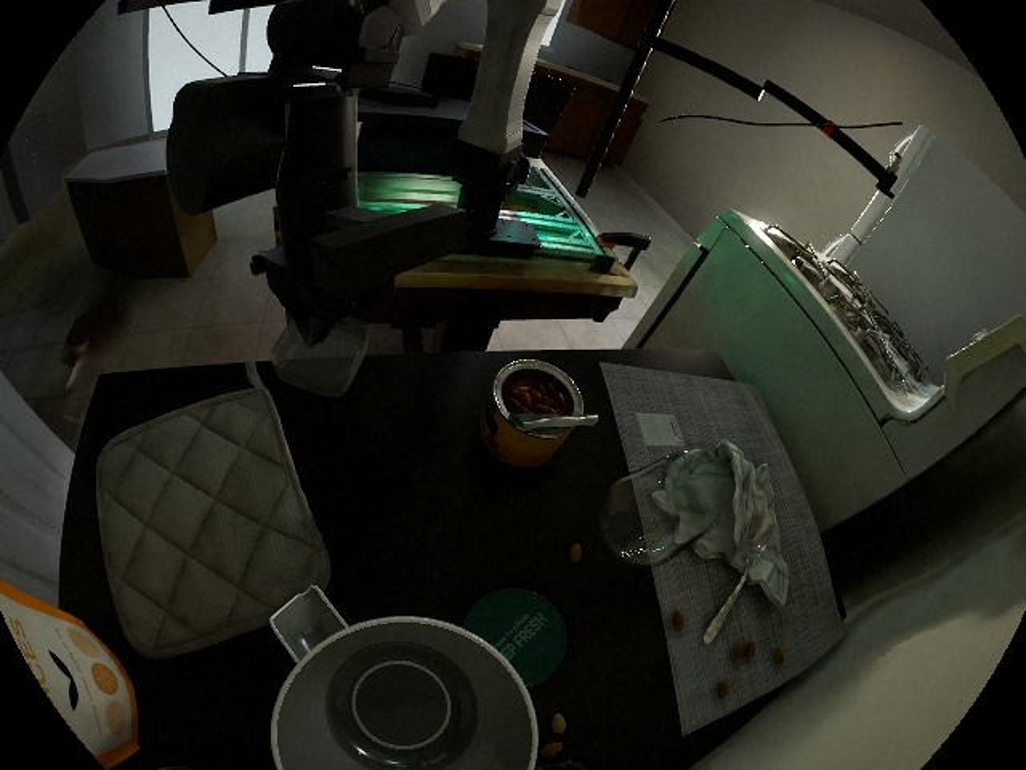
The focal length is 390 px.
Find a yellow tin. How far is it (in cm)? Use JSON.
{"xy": [515, 445], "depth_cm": 33.7}
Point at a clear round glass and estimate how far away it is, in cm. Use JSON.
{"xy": [627, 528], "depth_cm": 28.4}
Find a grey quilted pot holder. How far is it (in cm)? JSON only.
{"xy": [236, 518], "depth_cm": 23.7}
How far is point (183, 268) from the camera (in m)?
1.21
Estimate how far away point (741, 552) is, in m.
0.35
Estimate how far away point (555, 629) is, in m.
0.27
